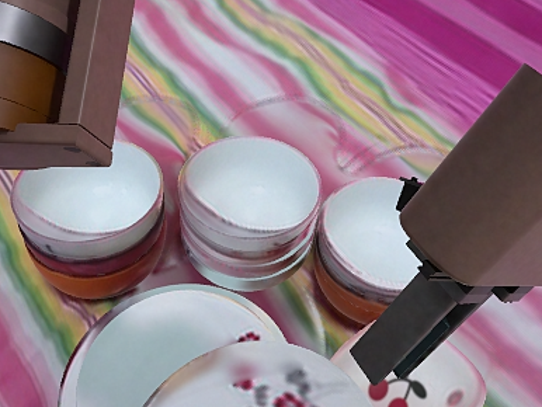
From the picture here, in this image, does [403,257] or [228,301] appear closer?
[228,301]

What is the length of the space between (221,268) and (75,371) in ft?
0.472

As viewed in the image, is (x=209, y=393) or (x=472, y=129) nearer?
(x=472, y=129)

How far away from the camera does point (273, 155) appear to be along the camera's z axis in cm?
59.3

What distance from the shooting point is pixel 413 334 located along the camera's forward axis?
0.297 m

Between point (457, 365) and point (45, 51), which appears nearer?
point (45, 51)

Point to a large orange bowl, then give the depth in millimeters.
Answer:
(96, 284), 529 millimeters

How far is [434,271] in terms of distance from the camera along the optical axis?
0.235 metres

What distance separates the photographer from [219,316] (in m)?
0.506

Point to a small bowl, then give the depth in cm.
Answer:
(353, 312), 53.3 cm

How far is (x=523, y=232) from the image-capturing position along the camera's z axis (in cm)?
22.8

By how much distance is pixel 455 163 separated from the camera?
23.5cm

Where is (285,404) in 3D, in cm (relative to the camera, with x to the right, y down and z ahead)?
(0.9, 12.3, 37.0)

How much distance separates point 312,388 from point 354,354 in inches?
2.38

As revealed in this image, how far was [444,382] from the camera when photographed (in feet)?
1.577

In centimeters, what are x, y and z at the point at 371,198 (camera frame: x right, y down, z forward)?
(10.1, -0.5, 59.1)

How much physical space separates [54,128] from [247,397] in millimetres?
241

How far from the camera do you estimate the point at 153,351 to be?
492 mm

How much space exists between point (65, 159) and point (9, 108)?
0.082 feet
